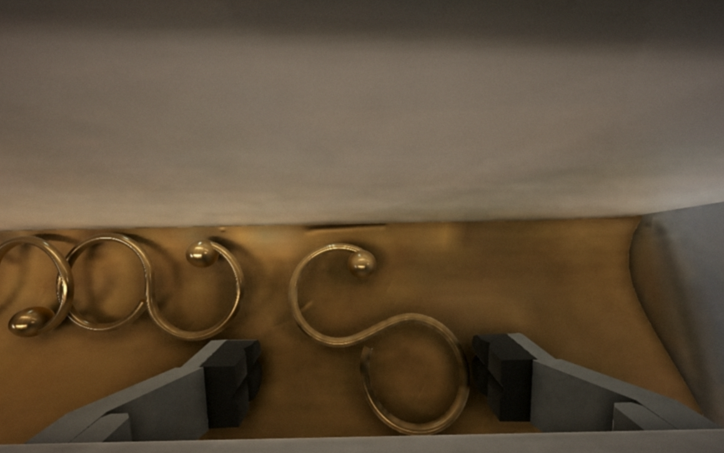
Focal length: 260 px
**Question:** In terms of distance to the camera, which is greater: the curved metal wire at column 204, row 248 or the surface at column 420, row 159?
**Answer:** The curved metal wire at column 204, row 248

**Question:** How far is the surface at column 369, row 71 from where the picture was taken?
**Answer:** 0.021 metres

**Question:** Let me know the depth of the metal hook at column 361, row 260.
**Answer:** 0.090 metres

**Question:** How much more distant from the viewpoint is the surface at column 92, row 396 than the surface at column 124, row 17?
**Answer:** 0.066 metres

